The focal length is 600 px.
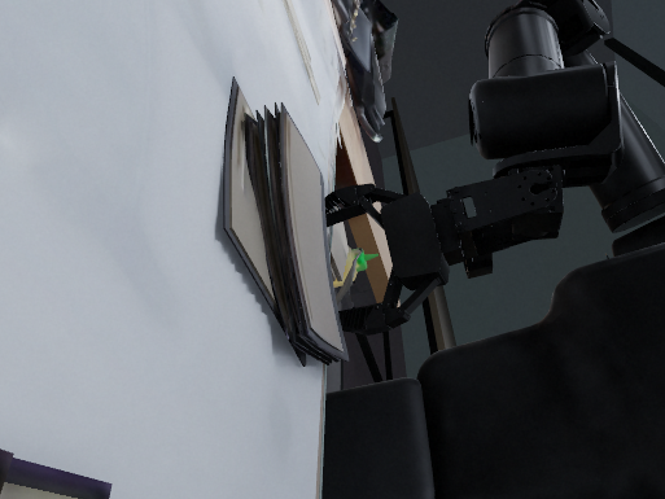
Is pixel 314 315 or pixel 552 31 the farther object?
pixel 552 31

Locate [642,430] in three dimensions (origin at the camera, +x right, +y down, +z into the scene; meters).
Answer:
(0.237, 0.139, 0.466)

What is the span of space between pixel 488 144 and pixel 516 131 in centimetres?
2.7

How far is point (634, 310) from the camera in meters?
0.56

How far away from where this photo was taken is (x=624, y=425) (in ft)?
1.57

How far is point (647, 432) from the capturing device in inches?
18.21

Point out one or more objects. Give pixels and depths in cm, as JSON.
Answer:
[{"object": "beige panel", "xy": [313, 281], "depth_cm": 47.0}]

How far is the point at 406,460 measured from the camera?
1.801 feet

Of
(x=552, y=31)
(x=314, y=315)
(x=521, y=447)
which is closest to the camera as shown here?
(x=314, y=315)

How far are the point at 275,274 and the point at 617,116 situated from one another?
0.32 metres

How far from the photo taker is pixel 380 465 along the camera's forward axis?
55.3 centimetres

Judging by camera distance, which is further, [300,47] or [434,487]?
[300,47]

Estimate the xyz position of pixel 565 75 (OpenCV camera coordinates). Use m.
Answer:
(0.205, -0.153, 0.540)

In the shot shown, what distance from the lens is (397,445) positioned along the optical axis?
56.6 cm

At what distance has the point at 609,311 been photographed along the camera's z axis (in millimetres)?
570

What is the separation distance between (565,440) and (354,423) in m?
0.20

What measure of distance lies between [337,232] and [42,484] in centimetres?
88.7

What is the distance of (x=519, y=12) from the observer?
0.68 m
